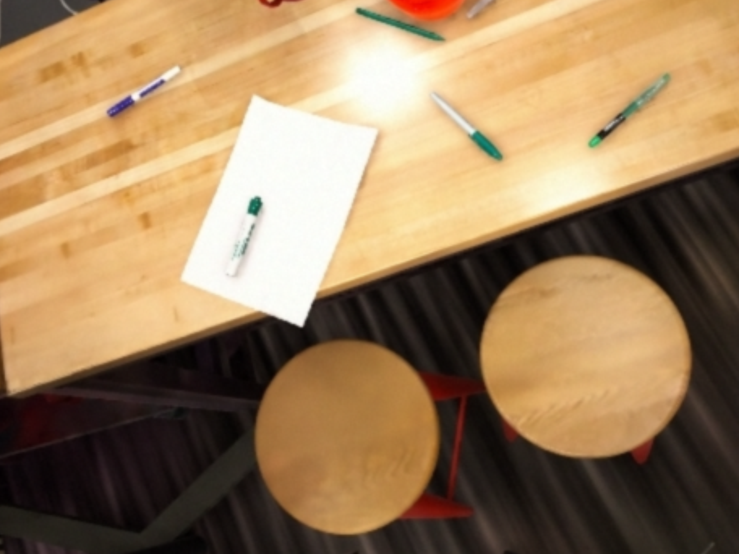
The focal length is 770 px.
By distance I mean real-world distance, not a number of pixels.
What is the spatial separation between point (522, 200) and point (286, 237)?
331 mm

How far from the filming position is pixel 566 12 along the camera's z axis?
3.438 ft

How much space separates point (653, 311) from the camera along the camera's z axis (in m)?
1.242

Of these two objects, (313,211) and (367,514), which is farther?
(367,514)

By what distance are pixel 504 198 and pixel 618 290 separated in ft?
1.173

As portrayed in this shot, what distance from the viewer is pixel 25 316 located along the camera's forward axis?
1182 mm

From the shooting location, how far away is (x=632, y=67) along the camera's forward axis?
39.67 inches

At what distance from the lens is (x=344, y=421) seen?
1.342 m

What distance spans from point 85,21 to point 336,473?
86.7 centimetres

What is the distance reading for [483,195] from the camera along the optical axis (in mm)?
1026

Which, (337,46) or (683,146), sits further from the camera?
(337,46)

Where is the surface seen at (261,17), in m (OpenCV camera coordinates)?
(-0.165, -0.400, 1.179)

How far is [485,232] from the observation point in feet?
3.331

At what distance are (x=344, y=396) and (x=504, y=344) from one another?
0.956 feet

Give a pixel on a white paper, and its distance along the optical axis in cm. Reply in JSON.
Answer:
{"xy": [284, 240], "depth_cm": 109.0}

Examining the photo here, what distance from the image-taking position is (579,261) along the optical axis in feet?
4.228

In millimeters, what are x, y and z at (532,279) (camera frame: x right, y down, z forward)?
(274, 4, 1303)

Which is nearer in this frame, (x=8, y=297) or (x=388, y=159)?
(x=388, y=159)
